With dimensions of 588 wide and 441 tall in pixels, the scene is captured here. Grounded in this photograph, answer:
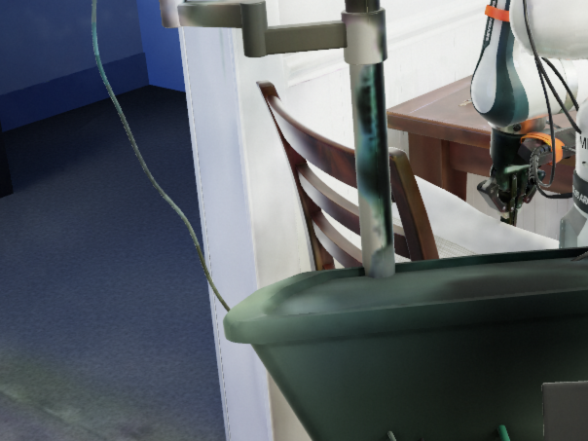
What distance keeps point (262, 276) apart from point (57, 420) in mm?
858

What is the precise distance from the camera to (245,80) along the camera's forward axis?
204.5 cm

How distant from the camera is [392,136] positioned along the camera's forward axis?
2400 mm

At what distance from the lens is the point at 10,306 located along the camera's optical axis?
132.88 inches

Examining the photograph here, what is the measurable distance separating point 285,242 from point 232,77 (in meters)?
0.356

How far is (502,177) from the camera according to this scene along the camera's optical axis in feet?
5.865

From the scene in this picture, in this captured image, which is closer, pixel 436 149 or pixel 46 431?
pixel 436 149

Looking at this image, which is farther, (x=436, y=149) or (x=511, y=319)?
(x=436, y=149)

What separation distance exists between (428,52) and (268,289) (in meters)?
1.372

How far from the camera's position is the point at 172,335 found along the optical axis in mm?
3125

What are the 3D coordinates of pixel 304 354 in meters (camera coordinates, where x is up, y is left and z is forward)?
(-0.131, -0.010, 1.117)

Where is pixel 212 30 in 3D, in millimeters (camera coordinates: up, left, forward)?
(341, 146, 2047)

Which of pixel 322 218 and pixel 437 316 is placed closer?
pixel 437 316

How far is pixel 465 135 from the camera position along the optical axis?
220.8 centimetres

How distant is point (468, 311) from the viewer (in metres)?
1.100

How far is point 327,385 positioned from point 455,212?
0.852 meters

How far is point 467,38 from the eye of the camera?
251.5 cm
